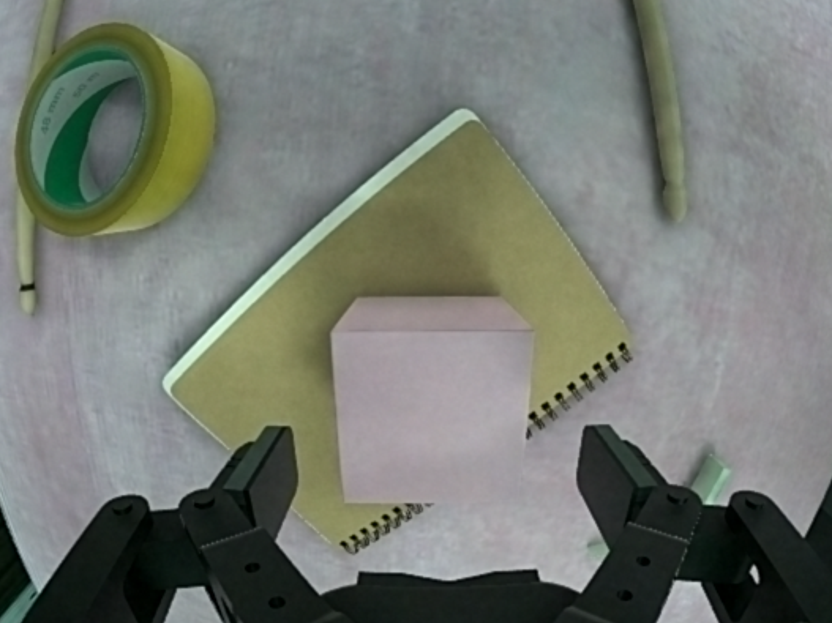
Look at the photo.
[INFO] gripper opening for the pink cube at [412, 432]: 0.068 m
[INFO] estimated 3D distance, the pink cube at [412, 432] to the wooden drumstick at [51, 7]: 0.325 m
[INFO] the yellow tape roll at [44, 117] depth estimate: 0.159 m
